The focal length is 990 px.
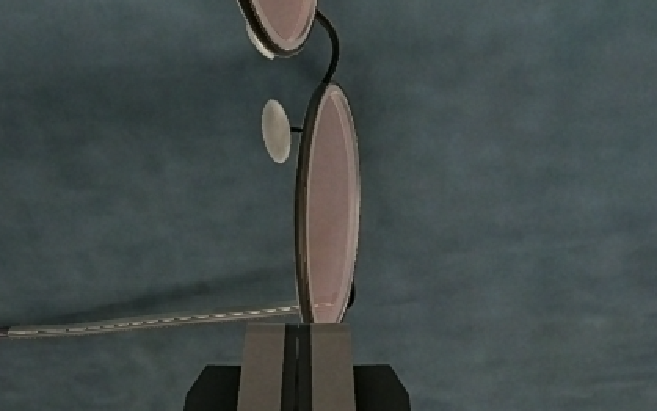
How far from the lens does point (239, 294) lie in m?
0.255

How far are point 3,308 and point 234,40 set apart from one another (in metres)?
0.101

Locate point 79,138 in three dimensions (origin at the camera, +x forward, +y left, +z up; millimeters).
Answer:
(225, 57, 15)

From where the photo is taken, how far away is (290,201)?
0.236 metres

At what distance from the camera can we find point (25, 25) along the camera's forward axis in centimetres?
20.7

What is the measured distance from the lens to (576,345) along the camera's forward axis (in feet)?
0.874

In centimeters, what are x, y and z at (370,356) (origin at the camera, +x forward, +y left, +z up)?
(26.9, -1.1, -4.1)

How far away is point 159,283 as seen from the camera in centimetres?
25.2

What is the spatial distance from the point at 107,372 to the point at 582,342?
128mm

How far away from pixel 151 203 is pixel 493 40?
8.9 centimetres

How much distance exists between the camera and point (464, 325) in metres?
0.262

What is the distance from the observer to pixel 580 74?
21.5cm

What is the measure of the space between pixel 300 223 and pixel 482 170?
64mm

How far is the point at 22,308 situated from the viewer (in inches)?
10.15

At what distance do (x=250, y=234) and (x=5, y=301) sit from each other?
0.224 ft

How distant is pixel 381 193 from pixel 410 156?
1.3 cm

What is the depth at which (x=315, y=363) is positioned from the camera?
123mm

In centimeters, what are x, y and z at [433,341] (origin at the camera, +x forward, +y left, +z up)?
(26.5, -2.8, -3.6)
